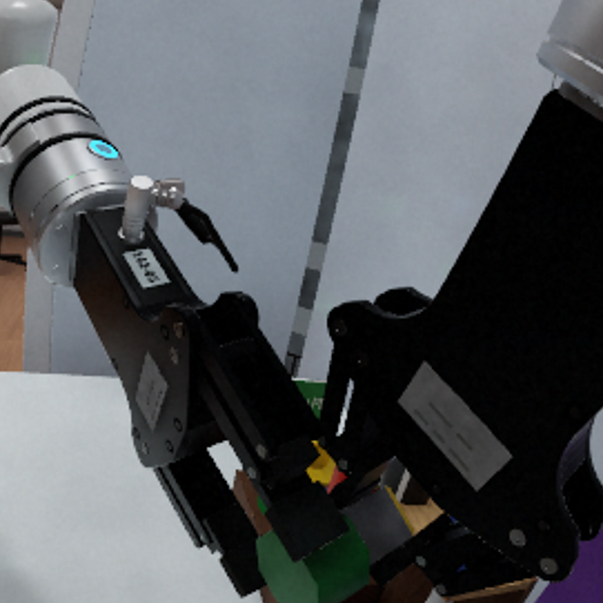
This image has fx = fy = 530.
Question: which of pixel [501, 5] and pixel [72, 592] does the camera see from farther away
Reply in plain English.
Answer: Pixel [501, 5] is the farther one.

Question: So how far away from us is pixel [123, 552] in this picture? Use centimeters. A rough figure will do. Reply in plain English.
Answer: Pixel [123, 552] sits about 39 centimetres away.

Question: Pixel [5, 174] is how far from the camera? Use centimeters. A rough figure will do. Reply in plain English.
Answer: Somewhere near 21 centimetres.

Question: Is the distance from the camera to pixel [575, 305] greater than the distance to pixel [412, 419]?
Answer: no

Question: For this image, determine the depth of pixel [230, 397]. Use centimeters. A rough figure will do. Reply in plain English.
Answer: About 13 centimetres from the camera.

